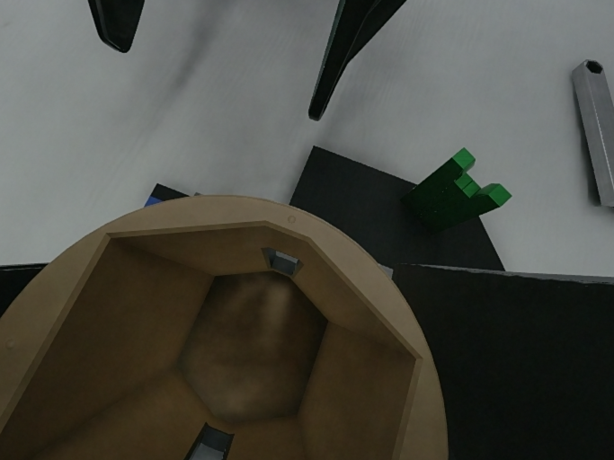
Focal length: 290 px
Question: If you stretched a string from the surface at <55, 110> straight to the surface at <440, 286>, how long would it be (m)?
Answer: 0.211 m

Question: Depth of the surface at <55, 110> from the viewer (m)?
Answer: 0.158 m

Question: Give me the range from the camera to the surface at <449, 238>. Use m.
Answer: 0.150 m

Question: Figure out whether the surface at <440, 286> or the surface at <42, 371> is nearer the camera.
Answer: the surface at <42, 371>

Question: Along the viewing direction, how far away is the surface at <26, 365> (m)?
Answer: 0.040 m

Question: Compute the depth of the surface at <469, 183> in camera coordinates. Use m.
Answer: 0.114 m

Question: Tell me how far into the scene the surface at <298, 315> sits, measured from the camera. Use m.
Answer: 0.123 m

